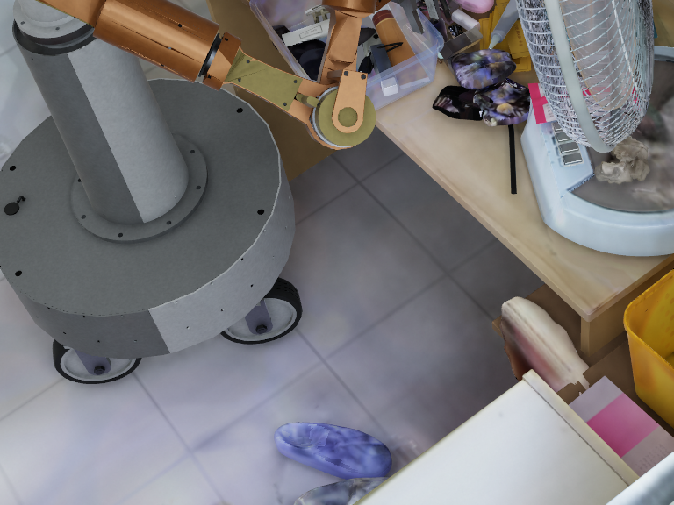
Compared with the crumpled beige cloth at (630, 148), is the white flat tube at (315, 31) closer to the camera? True or false?
=> false
Compared with the spot at pixel (579, 113), is the blue-purple shoe at (295, 443) closer to the camera? True or false?
=> false
Compared with the grey tube at (504, 24), is the spot at pixel (279, 401) closer to the camera? True or false?
=> false
Compared with the spot at pixel (548, 297), is the spot at pixel (339, 320) closer to the camera? True or false?
=> false
Compared with the spot at pixel (124, 482), is the spot at pixel (507, 337) closer to the camera? True or false?
=> true
